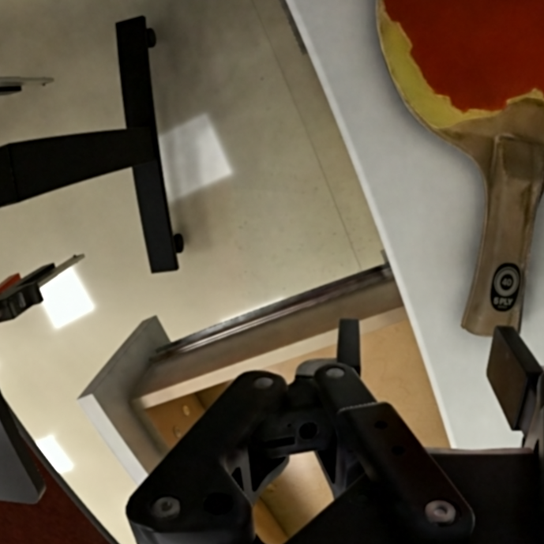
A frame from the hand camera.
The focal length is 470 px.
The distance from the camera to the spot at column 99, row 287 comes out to 124 centimeters.
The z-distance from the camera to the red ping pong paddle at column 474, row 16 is 19 centimeters.
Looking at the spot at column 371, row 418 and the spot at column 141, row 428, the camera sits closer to the spot at column 371, row 418.
